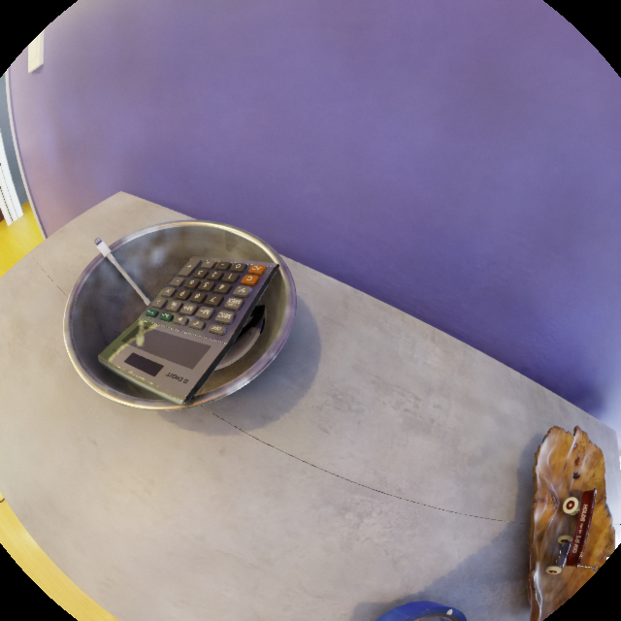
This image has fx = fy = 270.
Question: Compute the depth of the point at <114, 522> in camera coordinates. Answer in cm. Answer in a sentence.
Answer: It's 12.2 cm away.

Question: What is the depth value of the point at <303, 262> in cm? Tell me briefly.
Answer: 37.0 cm, roughly.

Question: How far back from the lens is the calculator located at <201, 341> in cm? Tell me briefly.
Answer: Close to 17.3 cm.

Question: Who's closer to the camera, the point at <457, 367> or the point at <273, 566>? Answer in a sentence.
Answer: The point at <273, 566> is nearer the lens.

